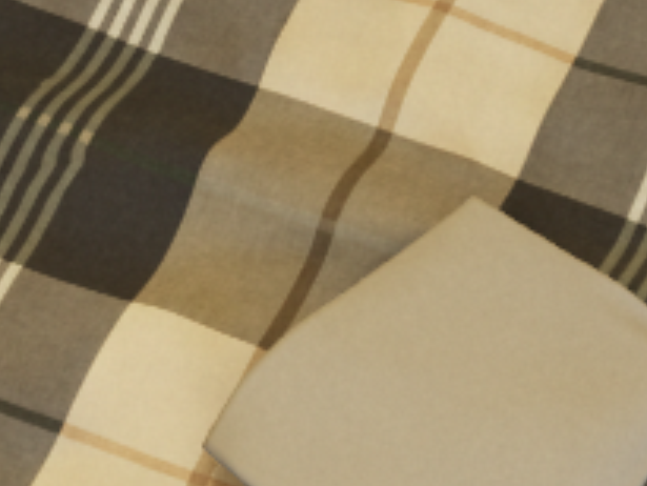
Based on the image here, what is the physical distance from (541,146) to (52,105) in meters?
0.252

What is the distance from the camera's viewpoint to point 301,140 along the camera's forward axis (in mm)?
1315

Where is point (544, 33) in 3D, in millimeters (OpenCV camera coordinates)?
(116, -111, 1340)

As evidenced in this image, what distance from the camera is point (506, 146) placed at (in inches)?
51.48

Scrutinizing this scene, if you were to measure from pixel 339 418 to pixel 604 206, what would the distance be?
0.651ft

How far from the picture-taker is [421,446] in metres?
1.180

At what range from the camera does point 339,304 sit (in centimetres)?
122.0

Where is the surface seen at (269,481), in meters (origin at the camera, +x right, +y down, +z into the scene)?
(-0.025, 0.109, 1.164)

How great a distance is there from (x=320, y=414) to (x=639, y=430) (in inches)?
5.94

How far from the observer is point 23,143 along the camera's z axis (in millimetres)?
1302

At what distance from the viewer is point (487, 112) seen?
131.6 centimetres

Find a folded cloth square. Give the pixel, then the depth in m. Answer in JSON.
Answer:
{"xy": [437, 474], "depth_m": 1.173}

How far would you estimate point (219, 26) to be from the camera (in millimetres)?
1358

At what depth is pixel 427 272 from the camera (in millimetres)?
1234
